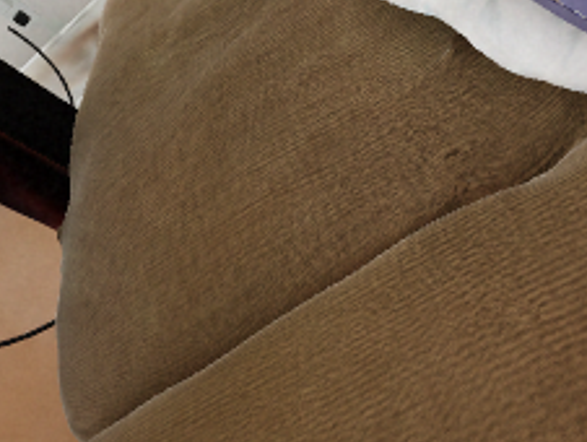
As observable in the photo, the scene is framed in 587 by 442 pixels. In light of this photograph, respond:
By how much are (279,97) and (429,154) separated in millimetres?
112

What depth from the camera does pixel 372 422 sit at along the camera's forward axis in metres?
0.20

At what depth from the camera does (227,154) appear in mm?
362

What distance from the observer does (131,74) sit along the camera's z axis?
48.0 cm

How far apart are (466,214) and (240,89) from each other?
19.3cm

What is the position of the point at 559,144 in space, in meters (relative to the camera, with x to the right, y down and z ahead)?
(0.117, -0.035, 0.245)

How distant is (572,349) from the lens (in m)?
0.16

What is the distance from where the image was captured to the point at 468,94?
276mm

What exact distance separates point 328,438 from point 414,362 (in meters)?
0.04

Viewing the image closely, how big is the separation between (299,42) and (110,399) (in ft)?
0.78

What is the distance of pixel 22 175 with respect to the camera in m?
0.53

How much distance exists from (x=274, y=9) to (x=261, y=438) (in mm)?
280

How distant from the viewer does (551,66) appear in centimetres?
21.6

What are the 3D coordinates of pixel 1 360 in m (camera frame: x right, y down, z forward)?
(-0.684, 0.350, 1.615)

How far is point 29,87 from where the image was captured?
0.57 metres

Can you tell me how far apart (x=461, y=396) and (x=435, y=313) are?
3.6 centimetres

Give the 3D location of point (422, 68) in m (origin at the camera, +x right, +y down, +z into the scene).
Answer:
(0.067, -0.076, 0.301)

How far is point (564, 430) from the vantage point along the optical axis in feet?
0.50
